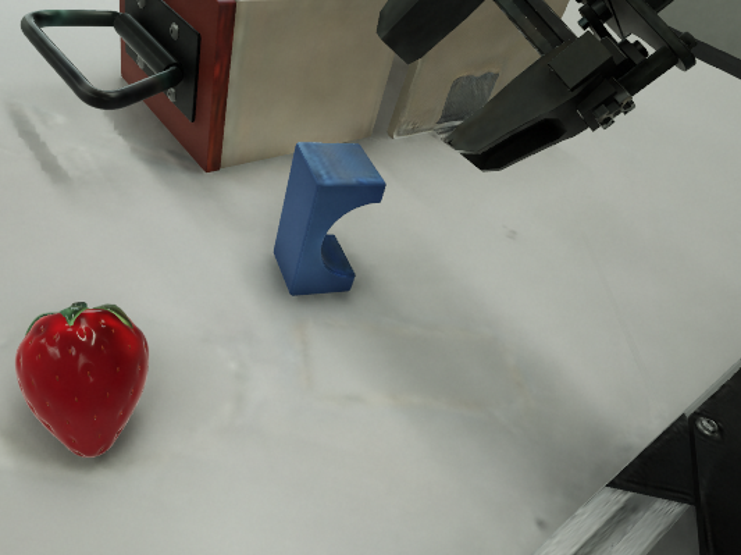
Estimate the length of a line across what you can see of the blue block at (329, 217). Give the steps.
Real span: about 6.6 cm
Endpoints: (313, 294), (345, 143)
Span in the image = sqrt((345 - 313)^2 + (294 - 143)^2) = 154 px
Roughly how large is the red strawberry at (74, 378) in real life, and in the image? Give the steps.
Real span: about 4.1 cm
Endpoints: (44, 425), (121, 309)
Span in the image = sqrt((121 - 44)^2 + (425 - 309)^2) = 139 px
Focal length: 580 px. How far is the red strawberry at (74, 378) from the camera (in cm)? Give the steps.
Distance from the camera = focal length * real span / span in the image = 580 * 4.1 / 139 = 17.1 cm
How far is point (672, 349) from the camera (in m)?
0.279
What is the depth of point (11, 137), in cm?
30.3
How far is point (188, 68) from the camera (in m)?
0.290
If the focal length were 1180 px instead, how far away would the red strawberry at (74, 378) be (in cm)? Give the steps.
Distance from the camera = focal length * real span / span in the image = 1180 * 4.1 / 139 = 34.8 cm
